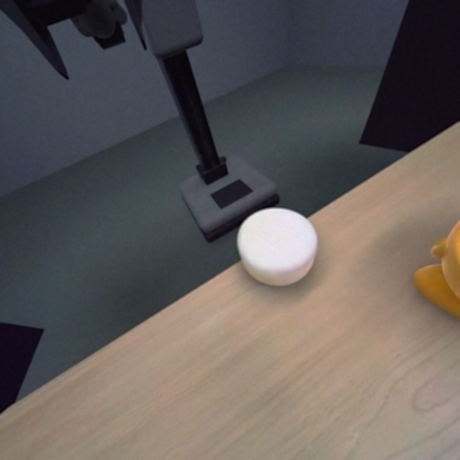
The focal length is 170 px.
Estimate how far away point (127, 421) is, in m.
0.119
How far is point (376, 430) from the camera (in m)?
0.092
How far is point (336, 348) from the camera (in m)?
0.116
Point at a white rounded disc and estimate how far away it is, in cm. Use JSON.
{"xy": [274, 243], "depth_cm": 13.4}
